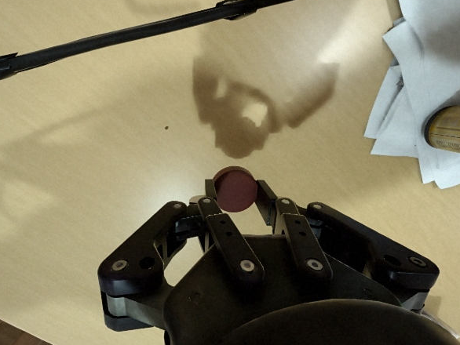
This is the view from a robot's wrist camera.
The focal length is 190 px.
**TCP to the dark pill bottle @ [457, 132], side/vertical/depth components, in cm?**
20.8 to the right; 4.8 up; 0.9 forward

